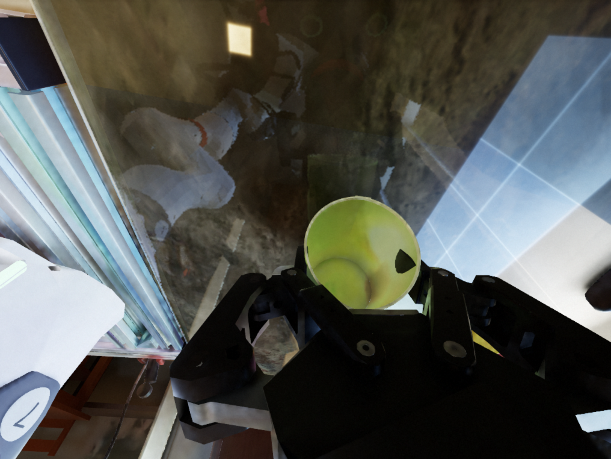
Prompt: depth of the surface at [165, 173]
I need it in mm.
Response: ~169 mm

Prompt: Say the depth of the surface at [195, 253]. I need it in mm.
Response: ~226 mm

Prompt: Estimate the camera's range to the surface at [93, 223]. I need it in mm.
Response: ~222 mm

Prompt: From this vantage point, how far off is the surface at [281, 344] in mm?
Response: ~365 mm

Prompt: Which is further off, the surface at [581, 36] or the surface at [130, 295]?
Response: the surface at [130, 295]

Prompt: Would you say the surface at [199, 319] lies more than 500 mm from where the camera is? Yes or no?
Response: no

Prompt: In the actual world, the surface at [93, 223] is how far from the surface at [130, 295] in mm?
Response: ~132 mm

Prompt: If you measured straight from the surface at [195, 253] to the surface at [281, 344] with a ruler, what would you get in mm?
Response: ~223 mm

